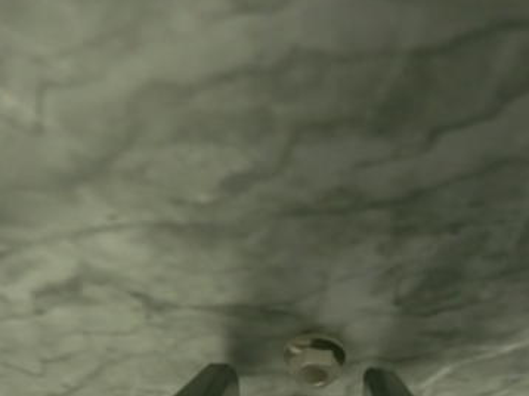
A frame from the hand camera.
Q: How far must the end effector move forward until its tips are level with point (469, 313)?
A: 0.5 cm.
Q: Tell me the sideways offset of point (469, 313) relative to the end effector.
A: Right 3.0 cm.
